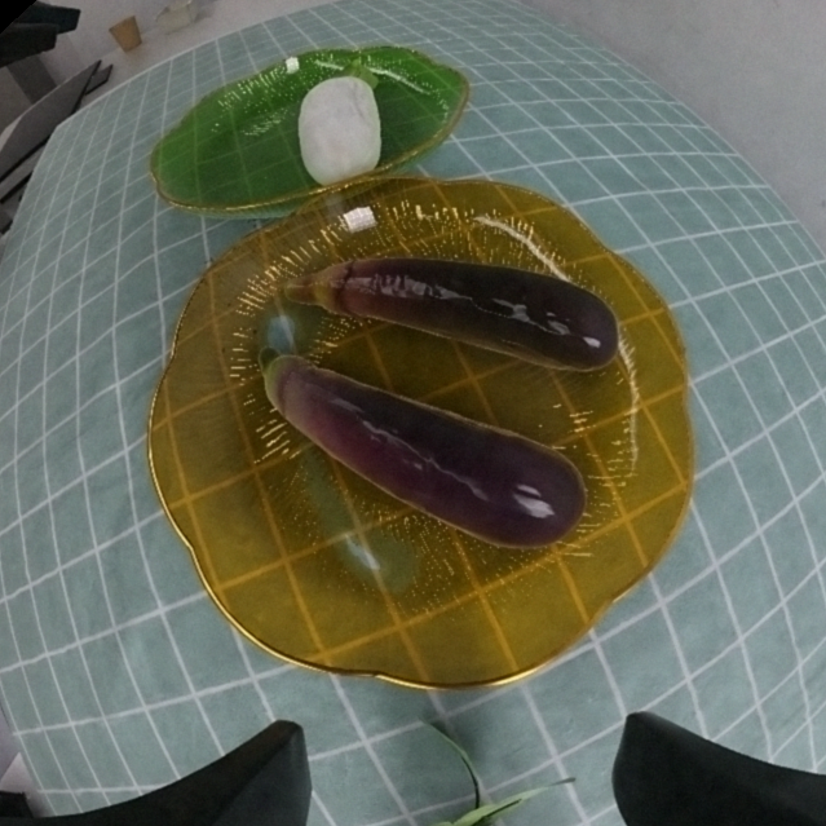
how far till the fingertips are even with the spot at pixel (521, 119)
[a] 7 in [b] 5 in
Answer: [a]
From where this photo was taken, how far away is the spot at pixel (96, 659)?
[a] 14 in [b] 7 in
Answer: [b]
side-to-side offset of the spot at pixel (341, 789) from fingertips
[a] 2 in to the left [b] 2 in to the right
Answer: [a]
Approach-axis distance from fingertips to the spot at pixel (341, 789), please.
[a] 7 in [b] 3 in [c] 13 in
Answer: [b]
As the gripper's camera sees it, which way, up or down, to aim at the spot at pixel (341, 789)?
[a] up [b] down
Answer: [b]
